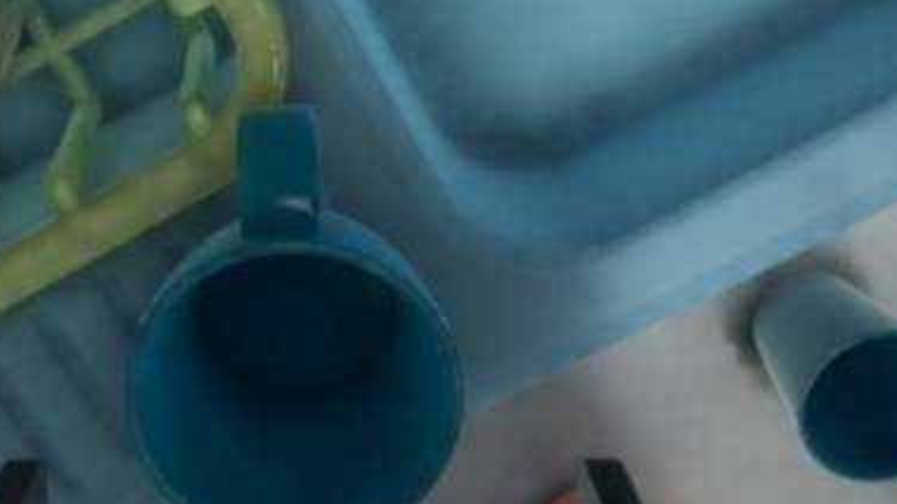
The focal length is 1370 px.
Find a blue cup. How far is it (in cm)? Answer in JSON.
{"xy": [240, 420], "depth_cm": 26.8}
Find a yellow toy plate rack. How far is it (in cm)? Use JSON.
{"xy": [13, 266], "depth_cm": 26.5}
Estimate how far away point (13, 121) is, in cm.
32.4
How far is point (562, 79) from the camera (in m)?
0.326
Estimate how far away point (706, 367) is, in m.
0.392
